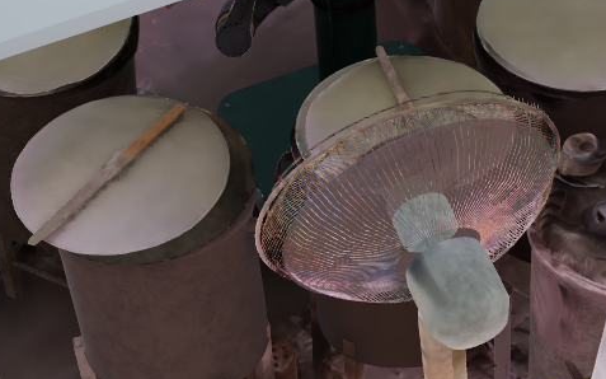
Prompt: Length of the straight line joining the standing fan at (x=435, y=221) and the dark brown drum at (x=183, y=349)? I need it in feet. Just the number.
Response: 3.0

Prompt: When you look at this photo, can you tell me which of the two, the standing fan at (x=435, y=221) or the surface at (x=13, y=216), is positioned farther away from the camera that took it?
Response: surface at (x=13, y=216)

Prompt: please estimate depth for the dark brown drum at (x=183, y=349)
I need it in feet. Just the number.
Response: 13.2

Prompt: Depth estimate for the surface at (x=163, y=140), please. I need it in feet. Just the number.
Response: 12.9

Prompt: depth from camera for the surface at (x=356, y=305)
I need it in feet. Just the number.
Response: 13.3

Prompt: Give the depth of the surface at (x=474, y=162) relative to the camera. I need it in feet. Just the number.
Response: 10.3

